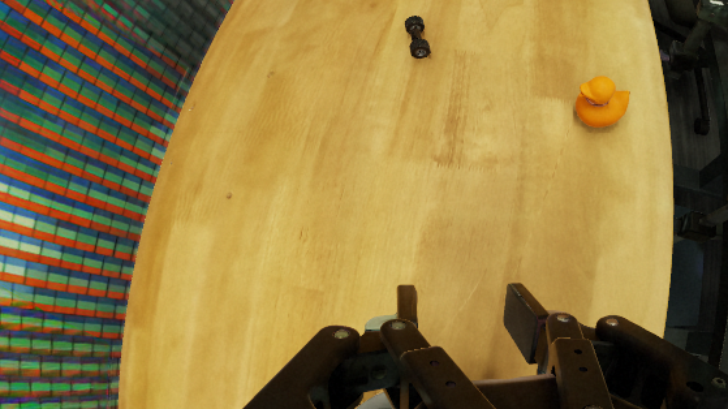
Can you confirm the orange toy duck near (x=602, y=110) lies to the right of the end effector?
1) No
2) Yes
2
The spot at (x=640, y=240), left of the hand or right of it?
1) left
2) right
2
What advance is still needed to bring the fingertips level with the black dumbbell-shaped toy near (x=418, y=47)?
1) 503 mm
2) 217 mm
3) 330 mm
2
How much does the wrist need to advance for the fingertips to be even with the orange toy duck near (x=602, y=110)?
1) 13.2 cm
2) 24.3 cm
1
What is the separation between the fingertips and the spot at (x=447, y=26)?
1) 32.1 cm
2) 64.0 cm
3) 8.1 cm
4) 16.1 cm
1
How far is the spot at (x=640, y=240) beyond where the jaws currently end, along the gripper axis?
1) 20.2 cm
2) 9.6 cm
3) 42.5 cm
2
